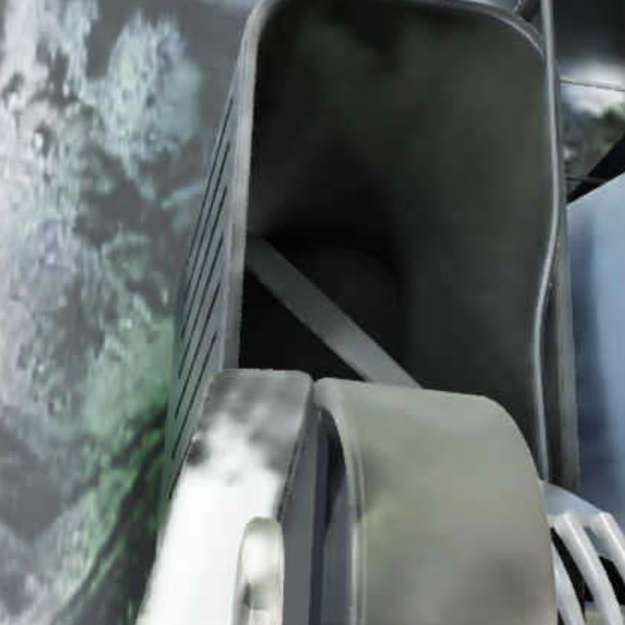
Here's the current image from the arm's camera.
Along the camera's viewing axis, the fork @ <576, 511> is 8.1 inches out.
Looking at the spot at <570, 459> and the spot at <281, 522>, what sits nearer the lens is the spot at <281, 522>.
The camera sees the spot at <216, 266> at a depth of 9.6 inches.
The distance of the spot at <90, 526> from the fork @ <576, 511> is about 7.3 inches.
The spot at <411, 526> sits 5.8 inches from the camera.
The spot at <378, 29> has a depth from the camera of 10.3 inches.
